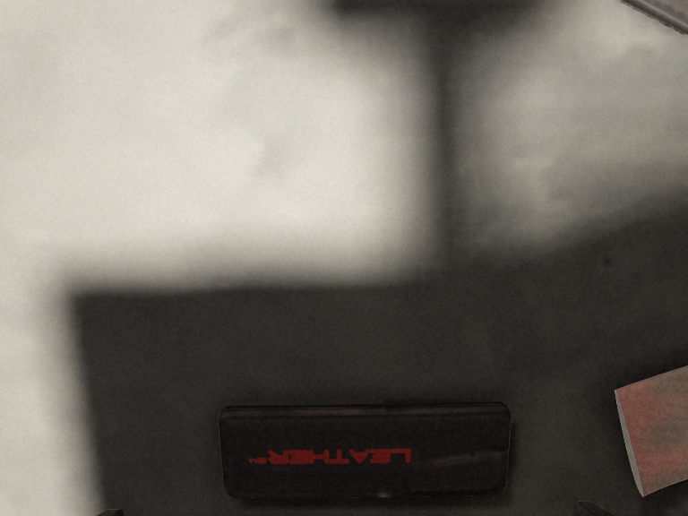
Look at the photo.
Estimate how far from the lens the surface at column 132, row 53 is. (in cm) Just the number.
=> 11.0
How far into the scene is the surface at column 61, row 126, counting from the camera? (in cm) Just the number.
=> 11.4
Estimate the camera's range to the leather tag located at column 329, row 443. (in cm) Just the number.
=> 13.0
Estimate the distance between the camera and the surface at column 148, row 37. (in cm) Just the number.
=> 10.9
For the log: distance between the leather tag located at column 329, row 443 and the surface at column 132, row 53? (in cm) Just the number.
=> 9.1
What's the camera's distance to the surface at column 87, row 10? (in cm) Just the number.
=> 10.8
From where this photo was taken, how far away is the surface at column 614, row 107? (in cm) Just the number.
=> 11.3
